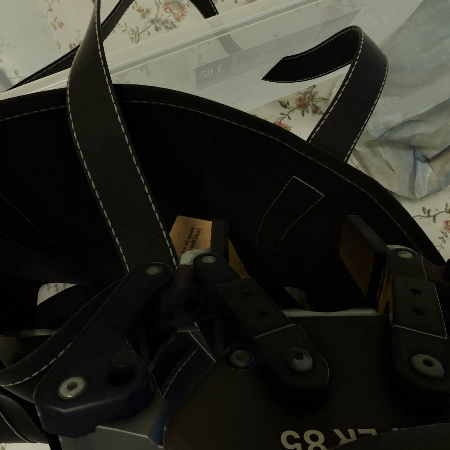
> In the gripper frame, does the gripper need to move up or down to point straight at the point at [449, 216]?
For pointing at the point at [449, 216], the required vertical shift in gripper coordinates is down.
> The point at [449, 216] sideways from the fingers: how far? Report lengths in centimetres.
From here, 29.0 cm right.
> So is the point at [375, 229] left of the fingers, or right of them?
Right, judging by the image.
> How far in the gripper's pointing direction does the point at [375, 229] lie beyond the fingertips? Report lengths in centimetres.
I'd say 3.0 cm.
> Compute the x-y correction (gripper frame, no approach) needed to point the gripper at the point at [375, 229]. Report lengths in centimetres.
It's 6.1 cm right and 1.3 cm down in the gripper's frame.
